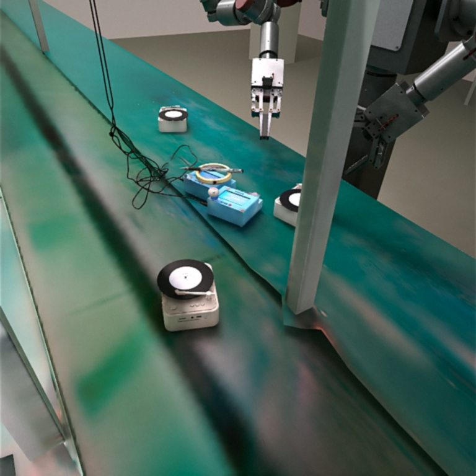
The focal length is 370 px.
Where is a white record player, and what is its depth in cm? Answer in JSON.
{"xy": [167, 122], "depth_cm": 127.6}
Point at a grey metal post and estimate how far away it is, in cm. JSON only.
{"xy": [316, 201], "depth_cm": 52.4}
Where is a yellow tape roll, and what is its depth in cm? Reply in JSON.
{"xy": [200, 179], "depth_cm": 93.6}
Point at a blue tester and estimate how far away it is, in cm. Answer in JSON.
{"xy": [232, 212], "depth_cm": 86.0}
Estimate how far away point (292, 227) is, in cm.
88.2
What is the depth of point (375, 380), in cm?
57.4
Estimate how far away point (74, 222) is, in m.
0.895
